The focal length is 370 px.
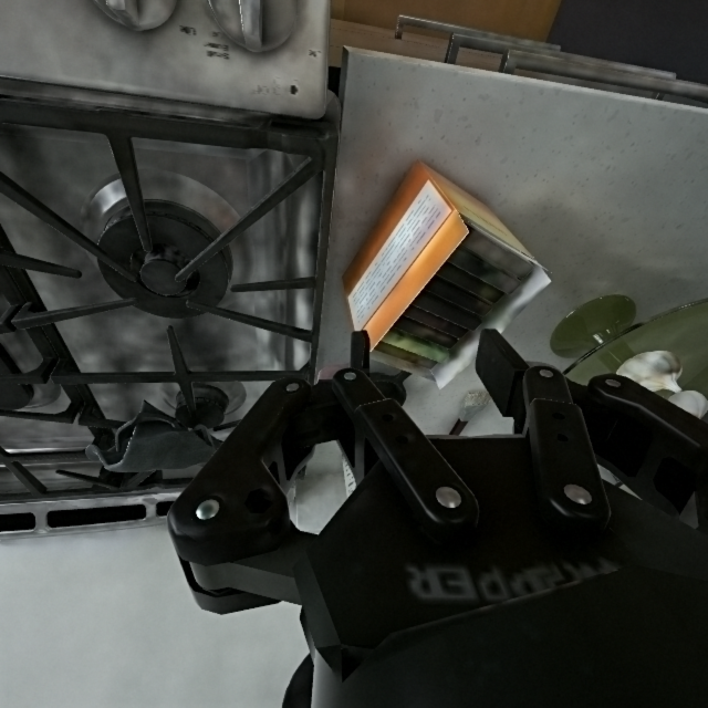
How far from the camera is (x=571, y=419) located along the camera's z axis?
93 mm

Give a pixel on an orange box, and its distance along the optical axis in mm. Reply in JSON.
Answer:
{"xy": [407, 237], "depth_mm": 298}

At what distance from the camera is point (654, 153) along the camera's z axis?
34.8cm

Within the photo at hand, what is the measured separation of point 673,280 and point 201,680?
0.809 m

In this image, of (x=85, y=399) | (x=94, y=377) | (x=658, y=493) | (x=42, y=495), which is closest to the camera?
(x=658, y=493)

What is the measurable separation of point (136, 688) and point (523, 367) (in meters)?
0.648

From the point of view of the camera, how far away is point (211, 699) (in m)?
0.478

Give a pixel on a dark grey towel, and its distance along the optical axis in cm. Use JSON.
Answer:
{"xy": [160, 440], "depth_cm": 39.9}

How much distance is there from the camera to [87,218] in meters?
0.345

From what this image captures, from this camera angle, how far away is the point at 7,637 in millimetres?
493

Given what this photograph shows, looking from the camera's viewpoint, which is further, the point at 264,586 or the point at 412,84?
the point at 412,84

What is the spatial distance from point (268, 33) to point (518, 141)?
0.722 ft

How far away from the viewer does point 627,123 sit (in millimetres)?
326

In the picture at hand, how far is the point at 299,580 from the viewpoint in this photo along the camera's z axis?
2.74 inches

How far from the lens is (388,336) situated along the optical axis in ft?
1.018

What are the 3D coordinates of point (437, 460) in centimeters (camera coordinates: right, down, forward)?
(1.8, 2.3, 8.1)

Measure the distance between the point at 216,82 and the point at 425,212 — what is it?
16.7cm

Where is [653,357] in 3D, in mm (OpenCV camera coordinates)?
(300, 4, 368)

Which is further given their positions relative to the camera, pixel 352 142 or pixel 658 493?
pixel 352 142
